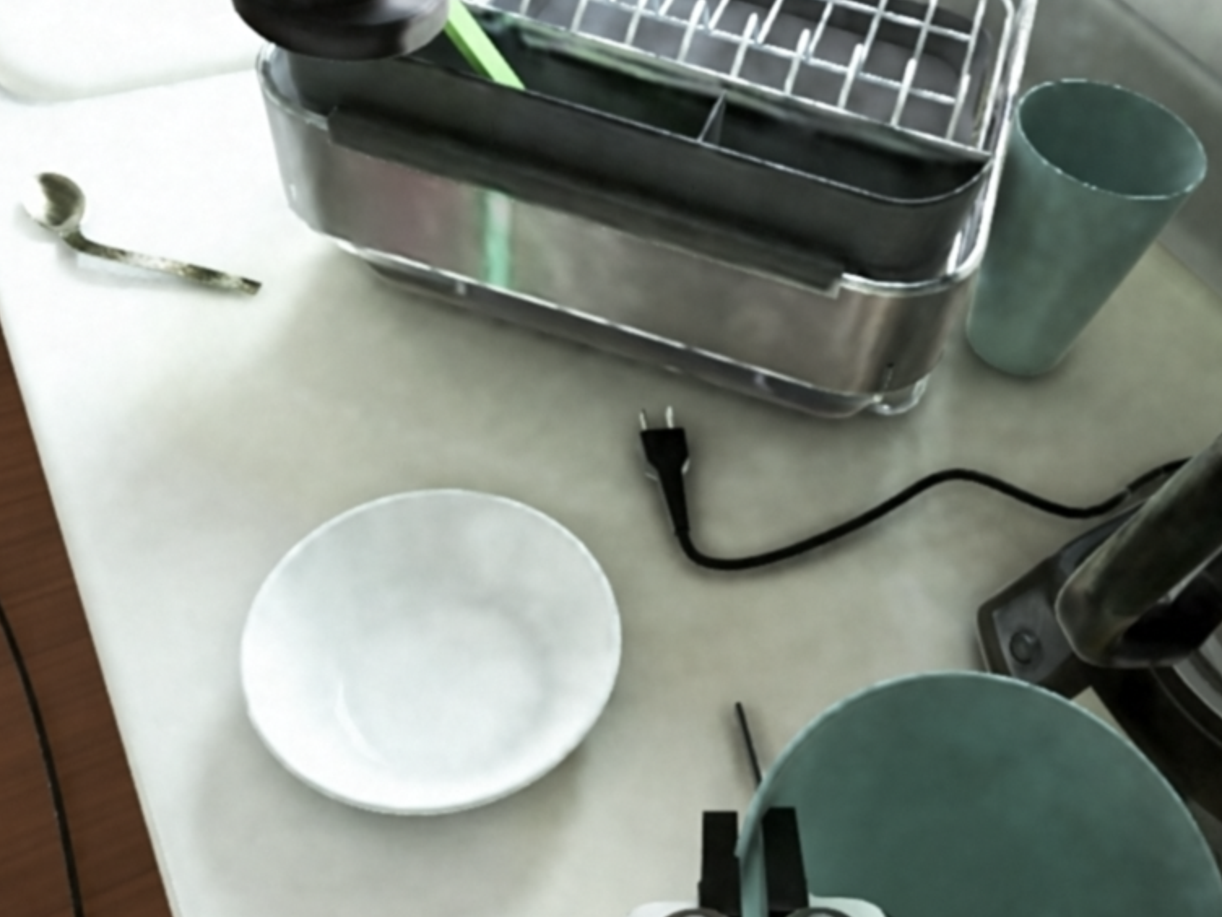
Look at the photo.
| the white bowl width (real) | 135 mm |
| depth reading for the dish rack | 437 mm |
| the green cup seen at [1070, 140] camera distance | 558 mm |
